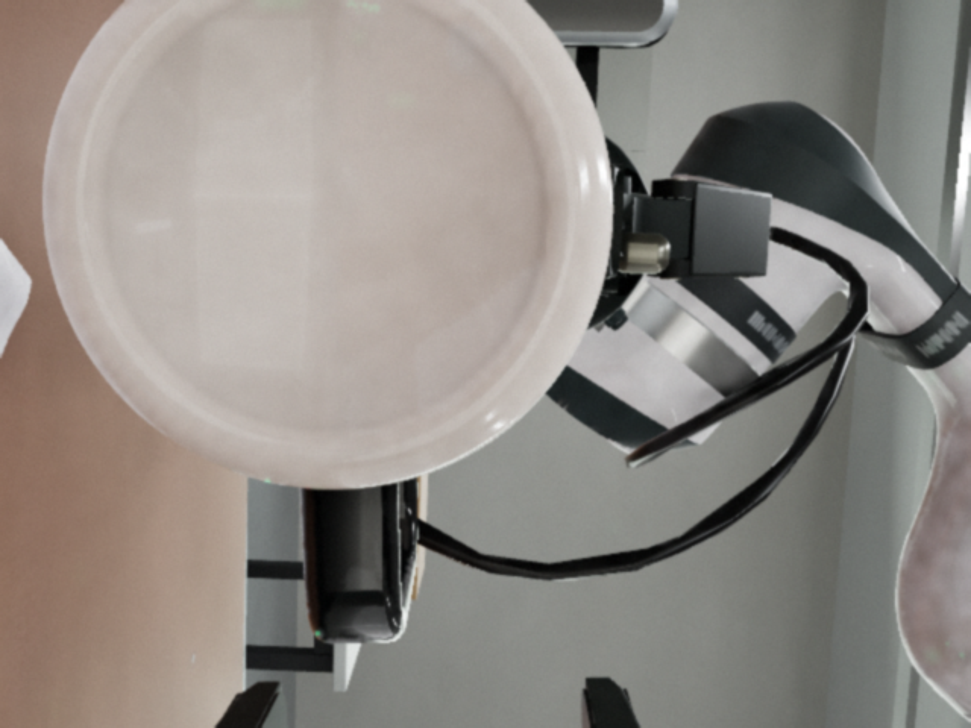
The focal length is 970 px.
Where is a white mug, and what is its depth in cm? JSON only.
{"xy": [366, 205], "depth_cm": 14.1}
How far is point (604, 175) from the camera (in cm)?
14.1
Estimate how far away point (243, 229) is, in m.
0.141
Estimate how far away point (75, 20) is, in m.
0.655
